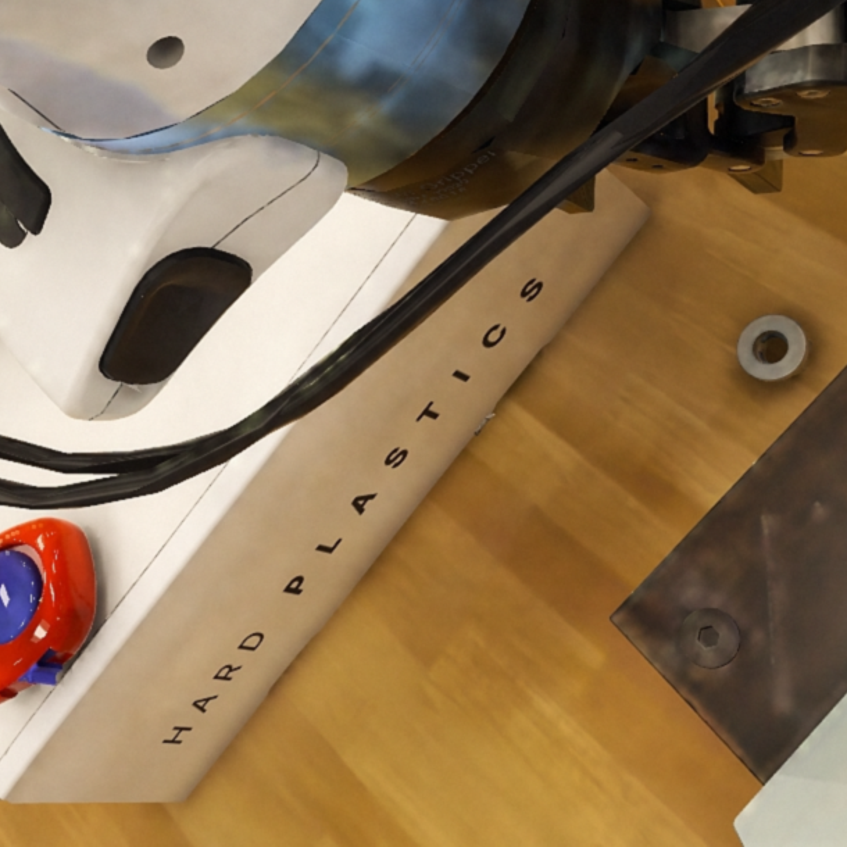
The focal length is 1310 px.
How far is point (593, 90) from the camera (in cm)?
24.0
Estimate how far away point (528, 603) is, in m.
0.511
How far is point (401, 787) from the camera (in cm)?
52.6
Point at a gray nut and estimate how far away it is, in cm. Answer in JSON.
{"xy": [787, 367], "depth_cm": 46.1}
